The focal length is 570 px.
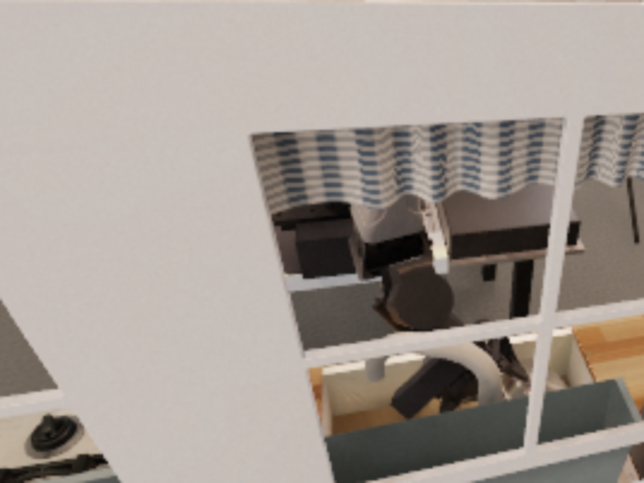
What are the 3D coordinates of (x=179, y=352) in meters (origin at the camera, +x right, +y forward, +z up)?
(-0.056, 0.319, -0.051)

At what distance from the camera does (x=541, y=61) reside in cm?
21.4

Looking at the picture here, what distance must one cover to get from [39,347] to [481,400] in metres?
0.303

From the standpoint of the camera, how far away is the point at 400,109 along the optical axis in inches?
9.15

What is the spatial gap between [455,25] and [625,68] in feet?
0.252

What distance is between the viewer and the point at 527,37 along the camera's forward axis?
0.685ft

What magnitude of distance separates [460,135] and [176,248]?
12.9 cm

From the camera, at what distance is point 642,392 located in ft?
1.995

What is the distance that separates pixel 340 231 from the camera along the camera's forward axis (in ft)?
2.617

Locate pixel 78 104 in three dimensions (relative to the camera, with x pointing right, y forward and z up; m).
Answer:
(-0.073, 0.240, 0.048)

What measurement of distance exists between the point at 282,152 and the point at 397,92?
62 millimetres

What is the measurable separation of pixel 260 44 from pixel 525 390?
0.566m

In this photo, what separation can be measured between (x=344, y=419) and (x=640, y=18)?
0.680 metres

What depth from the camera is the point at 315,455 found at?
37.9cm

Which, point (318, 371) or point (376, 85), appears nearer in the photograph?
point (376, 85)

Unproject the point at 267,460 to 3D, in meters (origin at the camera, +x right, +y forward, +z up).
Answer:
(-0.020, 0.379, -0.127)

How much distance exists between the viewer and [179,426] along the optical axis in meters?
0.355

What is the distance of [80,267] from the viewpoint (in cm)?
28.6

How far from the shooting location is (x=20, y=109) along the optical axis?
243mm
